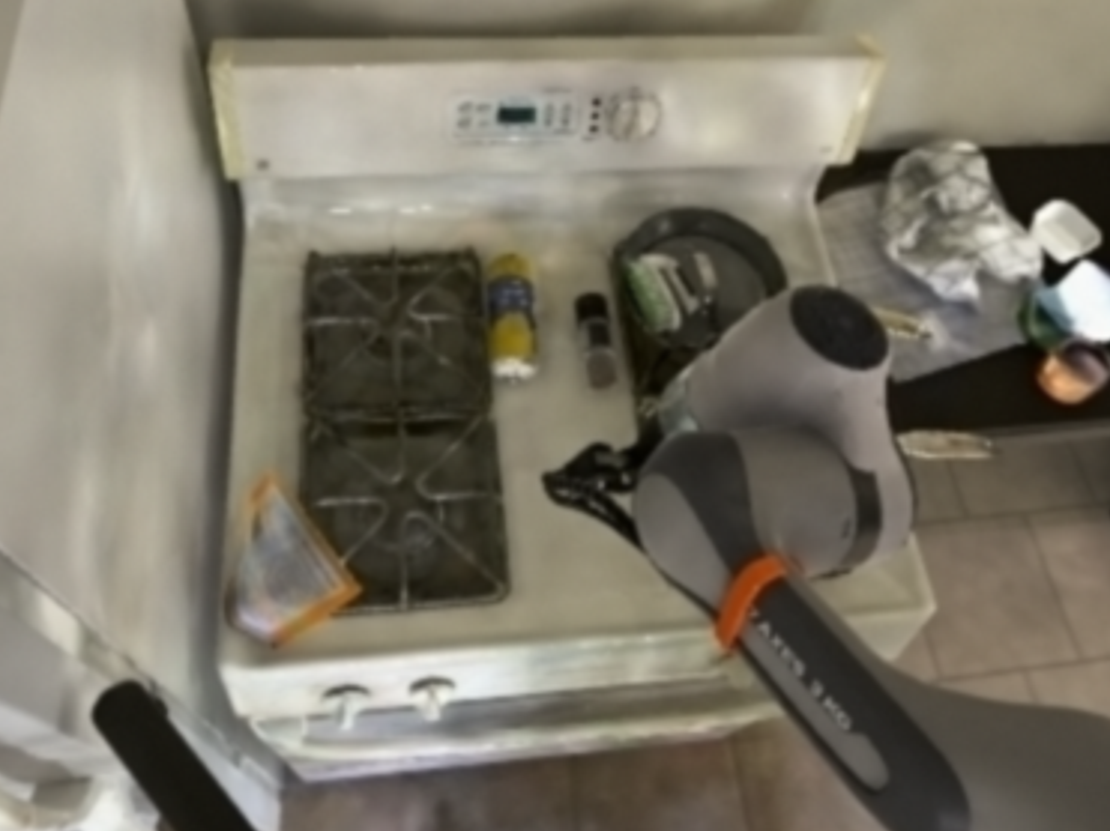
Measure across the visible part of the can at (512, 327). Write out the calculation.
Real span ≈ 15.2 cm
Edge pixels: (508, 254), (515, 378)
Span in the image = √((515 - 508)² + (378 - 254)²) = 124 px
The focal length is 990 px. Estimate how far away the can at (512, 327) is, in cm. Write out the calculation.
Distance from the camera = focal length × real span / span in the image = 990 × 15.2 / 124 = 121.4 cm
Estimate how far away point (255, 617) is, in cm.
96.9
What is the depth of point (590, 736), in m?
1.105
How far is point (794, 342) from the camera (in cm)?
61.2
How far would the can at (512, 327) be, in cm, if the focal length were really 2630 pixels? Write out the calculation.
Distance from the camera = focal length × real span / span in the image = 2630 × 15.2 / 124 = 322.4 cm
